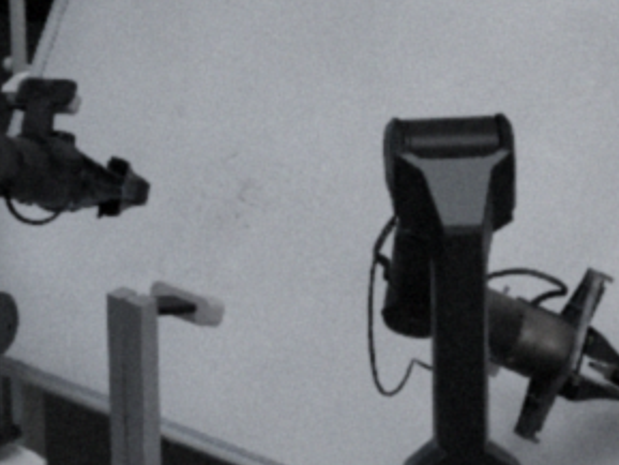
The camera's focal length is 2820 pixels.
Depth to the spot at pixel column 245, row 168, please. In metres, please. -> 2.87 m
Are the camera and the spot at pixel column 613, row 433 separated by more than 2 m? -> yes
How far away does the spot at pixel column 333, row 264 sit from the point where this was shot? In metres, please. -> 2.78 m
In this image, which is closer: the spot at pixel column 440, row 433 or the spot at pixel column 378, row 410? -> the spot at pixel column 440, row 433
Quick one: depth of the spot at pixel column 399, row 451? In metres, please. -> 2.68 m
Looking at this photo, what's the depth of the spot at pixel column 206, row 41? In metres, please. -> 2.94 m
